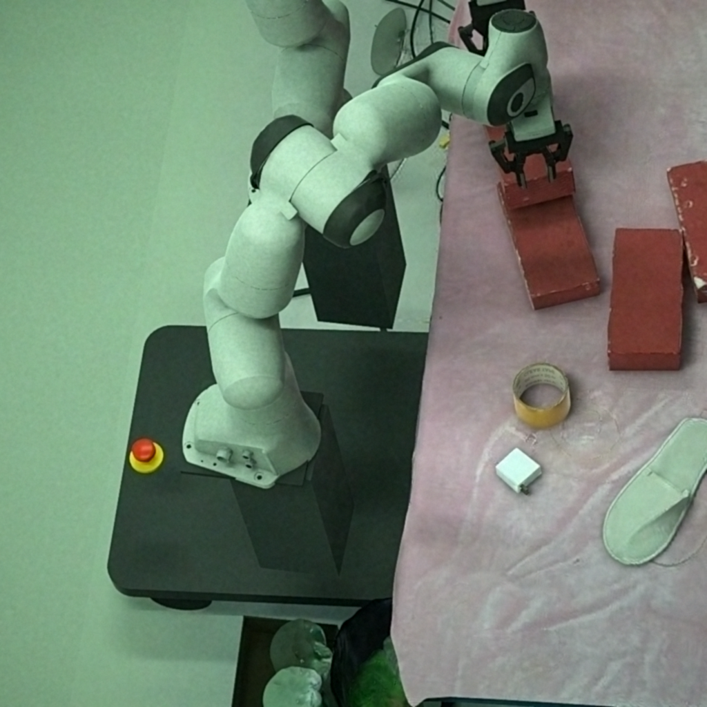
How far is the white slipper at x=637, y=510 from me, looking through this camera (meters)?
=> 4.02 m
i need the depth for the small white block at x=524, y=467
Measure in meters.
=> 4.08 m
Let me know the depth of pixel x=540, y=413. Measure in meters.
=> 4.10 m
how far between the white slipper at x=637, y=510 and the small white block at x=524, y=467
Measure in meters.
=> 0.19 m
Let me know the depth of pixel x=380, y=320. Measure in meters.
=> 4.67 m
